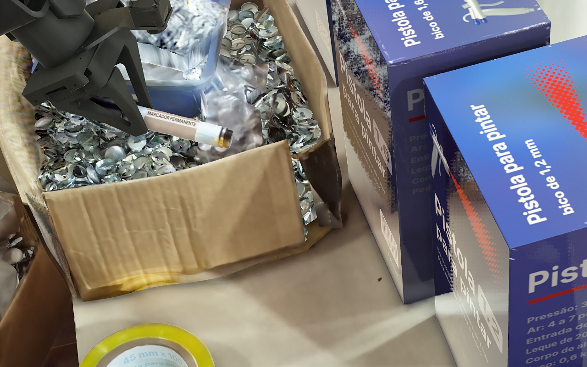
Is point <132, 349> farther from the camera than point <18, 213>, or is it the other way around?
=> point <18, 213>
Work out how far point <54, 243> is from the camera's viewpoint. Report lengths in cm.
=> 113.5
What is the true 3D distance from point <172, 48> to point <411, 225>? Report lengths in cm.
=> 29.6
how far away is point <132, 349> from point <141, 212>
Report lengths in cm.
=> 11.8
